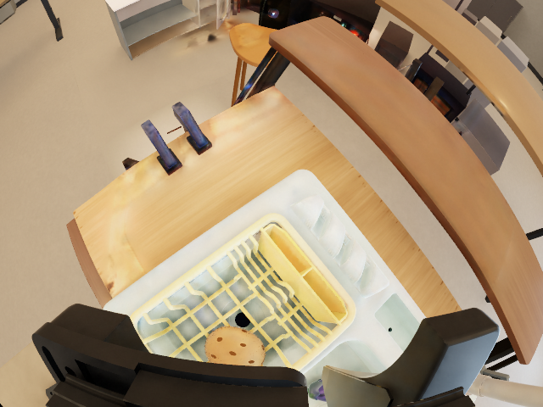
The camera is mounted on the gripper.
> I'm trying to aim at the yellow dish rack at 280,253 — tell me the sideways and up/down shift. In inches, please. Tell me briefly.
Move 0.2 inches right and 1.6 inches up.
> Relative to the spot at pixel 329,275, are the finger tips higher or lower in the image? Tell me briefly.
The finger tips are lower in the image.
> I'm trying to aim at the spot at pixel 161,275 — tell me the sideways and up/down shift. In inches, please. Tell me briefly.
Move 4.1 inches left and 0.9 inches up.
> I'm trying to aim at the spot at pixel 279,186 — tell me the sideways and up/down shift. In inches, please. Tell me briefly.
Move 0.1 inches right and 3.7 inches up.
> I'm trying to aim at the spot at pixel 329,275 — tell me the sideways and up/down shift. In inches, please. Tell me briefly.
Move 1.9 inches right and 0.8 inches up.
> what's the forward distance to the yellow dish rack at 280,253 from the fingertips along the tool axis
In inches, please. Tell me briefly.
4.0 inches forward.
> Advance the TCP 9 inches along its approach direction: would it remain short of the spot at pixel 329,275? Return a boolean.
false
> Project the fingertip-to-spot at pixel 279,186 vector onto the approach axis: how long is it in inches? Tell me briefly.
Looks like 5.6 inches.
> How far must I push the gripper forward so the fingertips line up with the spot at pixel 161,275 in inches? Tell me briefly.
3.3 inches along the approach axis.
